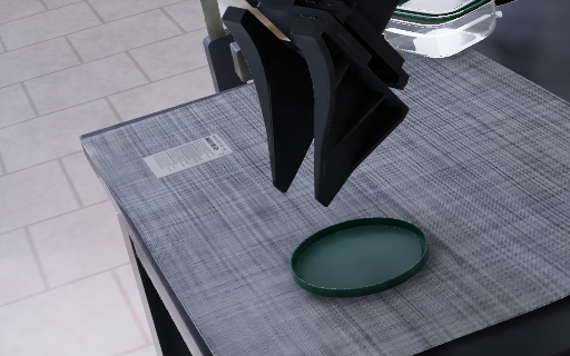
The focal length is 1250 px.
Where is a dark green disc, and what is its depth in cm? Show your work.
Position in the image: (346, 253)
Edges: (290, 271), (428, 243)
Span in pixels = sqrt((428 - 290)**2 + (271 - 243)**2) = 141 px
Actual span ~ 8.8 cm
Depth = focal length * actual span / span in pixels = 1250 * 8.8 / 141 = 78.0 cm
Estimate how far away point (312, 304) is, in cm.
74.3
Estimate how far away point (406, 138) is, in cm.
92.4
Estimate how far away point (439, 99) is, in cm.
97.6
